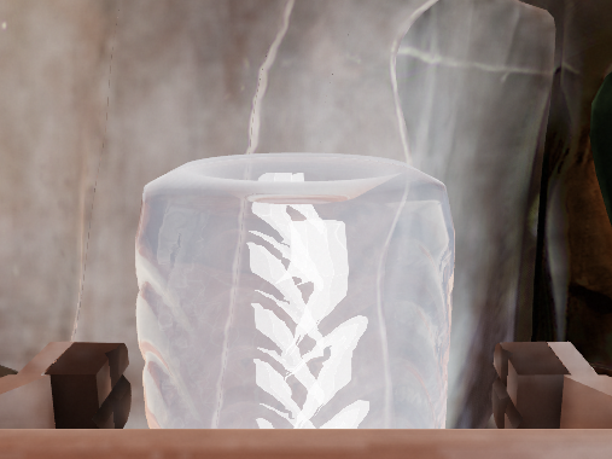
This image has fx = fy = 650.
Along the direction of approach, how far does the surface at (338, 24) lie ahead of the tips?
Approximately 29.2 cm
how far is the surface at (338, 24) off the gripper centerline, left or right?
0.6 cm to the right
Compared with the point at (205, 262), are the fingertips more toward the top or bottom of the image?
Bottom
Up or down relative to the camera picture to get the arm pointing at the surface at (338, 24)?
Up
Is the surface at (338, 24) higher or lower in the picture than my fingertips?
Higher
